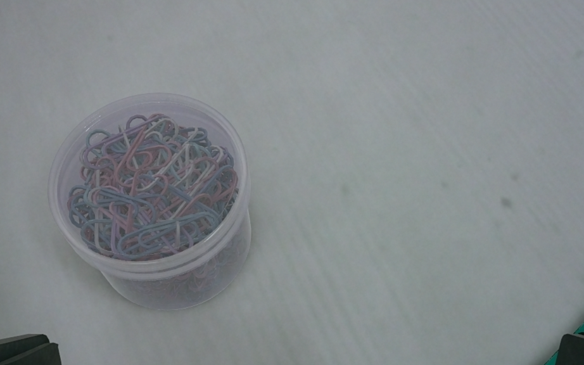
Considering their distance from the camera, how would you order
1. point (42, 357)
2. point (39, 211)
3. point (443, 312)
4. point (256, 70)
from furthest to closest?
point (256, 70) → point (39, 211) → point (443, 312) → point (42, 357)

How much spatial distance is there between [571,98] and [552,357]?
102 millimetres

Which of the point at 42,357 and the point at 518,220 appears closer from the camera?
the point at 42,357

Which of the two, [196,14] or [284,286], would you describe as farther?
[196,14]

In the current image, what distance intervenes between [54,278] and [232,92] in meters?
0.093

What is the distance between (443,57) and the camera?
0.265 m

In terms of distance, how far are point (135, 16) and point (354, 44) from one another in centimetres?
9.0

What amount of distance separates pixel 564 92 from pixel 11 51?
216mm

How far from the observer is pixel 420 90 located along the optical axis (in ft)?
0.846

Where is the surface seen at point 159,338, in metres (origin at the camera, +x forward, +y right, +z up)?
(0.215, -0.041, -0.049)

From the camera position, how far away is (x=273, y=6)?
0.920 ft

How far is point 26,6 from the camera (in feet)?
0.932

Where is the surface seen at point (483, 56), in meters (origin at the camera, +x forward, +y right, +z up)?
(0.265, 0.074, 0.049)

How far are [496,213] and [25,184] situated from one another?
0.165 m

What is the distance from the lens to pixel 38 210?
238 mm

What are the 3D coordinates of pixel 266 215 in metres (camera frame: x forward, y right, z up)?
(0.235, -0.009, -0.011)

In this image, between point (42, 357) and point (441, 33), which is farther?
point (441, 33)

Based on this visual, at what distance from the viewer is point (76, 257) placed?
0.229 metres

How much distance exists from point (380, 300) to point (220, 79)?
0.345 feet

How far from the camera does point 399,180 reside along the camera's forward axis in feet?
0.787

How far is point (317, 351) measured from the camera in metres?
0.212

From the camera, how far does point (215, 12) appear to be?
280 millimetres

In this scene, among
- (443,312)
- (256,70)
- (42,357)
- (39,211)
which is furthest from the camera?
(256,70)
